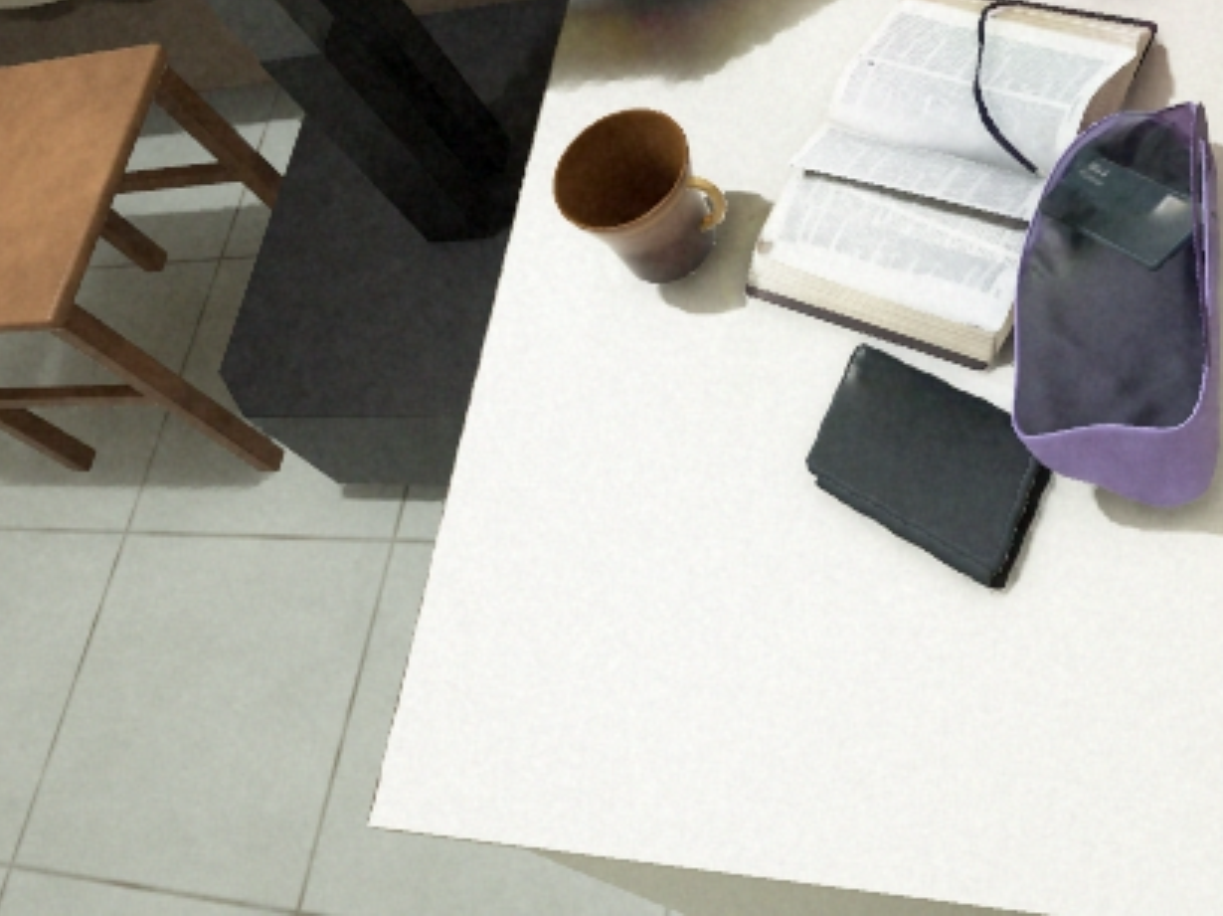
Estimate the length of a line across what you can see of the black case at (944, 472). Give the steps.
Real size ≈ 13.0 cm
Edge pixels: (823, 416), (1034, 515)
Size in the image = √((1034 - 823)² + (515 - 416)²) = 233 px
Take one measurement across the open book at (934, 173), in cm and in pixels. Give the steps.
Real size ≈ 23.7 cm
Edge pixels: (857, 330), (1020, 0)
Size in the image = √((1020 - 857)² + (330 - 0)²) = 368 px
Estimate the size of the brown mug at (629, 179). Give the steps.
Real size ≈ 11.2 cm
Edge pixels: (581, 131), (706, 256)
Size in the image = √((706 - 581)² + (256 - 131)²) = 177 px
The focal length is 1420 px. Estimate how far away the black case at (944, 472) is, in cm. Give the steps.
Distance = focal length · real size / size in the image = 1420 · 13.0 / 233 = 79.2 cm
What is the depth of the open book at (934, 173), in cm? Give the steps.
Distance = focal length · real size / size in the image = 1420 · 23.7 / 368 = 91.5 cm
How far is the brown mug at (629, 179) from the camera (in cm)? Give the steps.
Distance = focal length · real size / size in the image = 1420 · 11.2 / 177 = 89.9 cm
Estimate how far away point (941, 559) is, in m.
0.750
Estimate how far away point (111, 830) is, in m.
1.789
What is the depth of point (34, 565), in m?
2.062
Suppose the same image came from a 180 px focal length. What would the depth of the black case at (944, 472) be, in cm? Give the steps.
Distance = focal length · real size / size in the image = 180 · 13.0 / 233 = 10.0 cm
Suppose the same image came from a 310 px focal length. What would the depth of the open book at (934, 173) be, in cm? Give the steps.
Distance = focal length · real size / size in the image = 310 · 23.7 / 368 = 20.0 cm
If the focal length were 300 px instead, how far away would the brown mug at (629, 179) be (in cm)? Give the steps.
Distance = focal length · real size / size in the image = 300 · 11.2 / 177 = 19.0 cm
